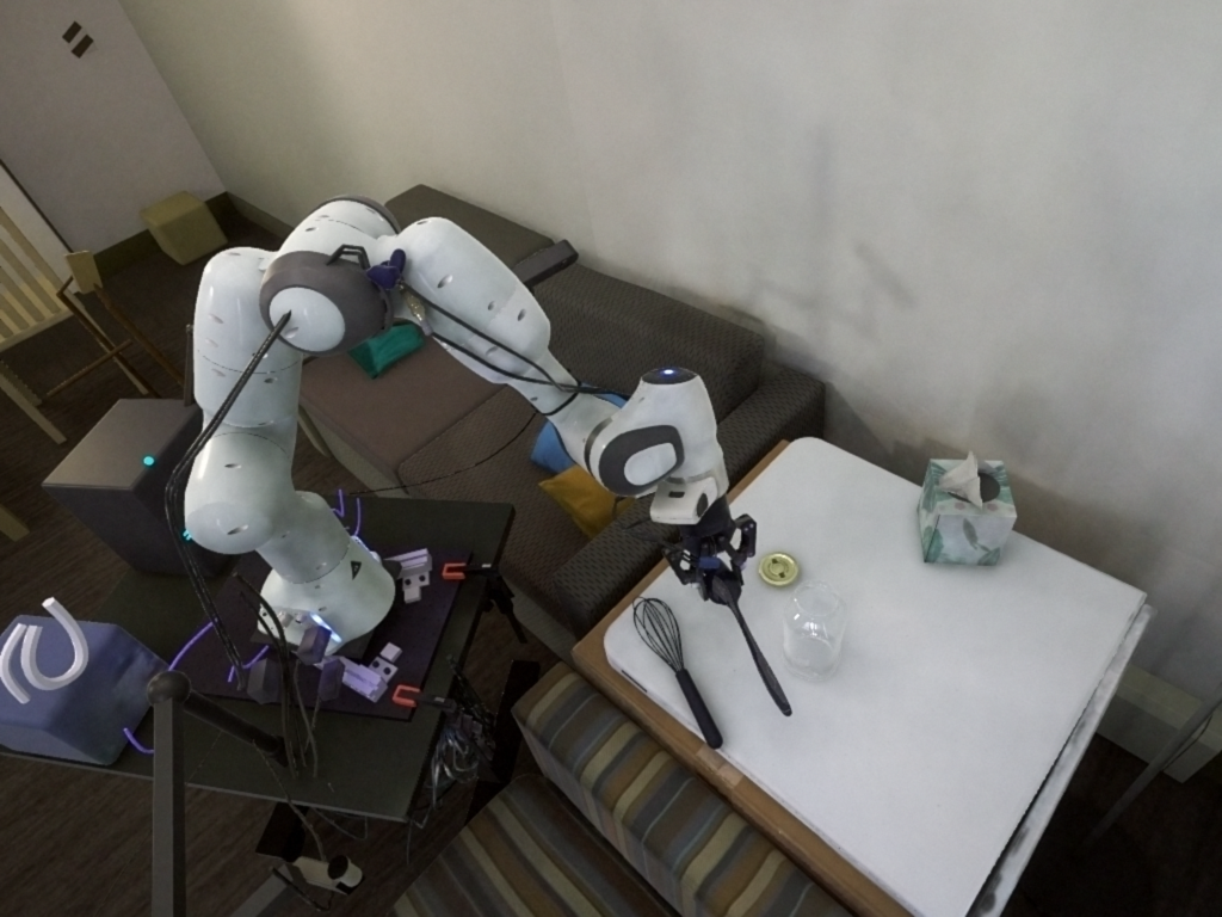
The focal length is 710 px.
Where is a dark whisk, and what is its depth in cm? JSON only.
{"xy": [687, 683], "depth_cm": 106.5}
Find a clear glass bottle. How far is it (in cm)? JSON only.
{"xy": [814, 629], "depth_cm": 96.8}
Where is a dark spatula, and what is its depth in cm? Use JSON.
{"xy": [728, 589], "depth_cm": 102.9}
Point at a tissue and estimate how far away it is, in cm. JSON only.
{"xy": [963, 484], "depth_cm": 108.4}
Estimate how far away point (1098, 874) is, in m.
1.390
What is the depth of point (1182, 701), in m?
1.405
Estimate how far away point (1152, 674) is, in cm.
144.5
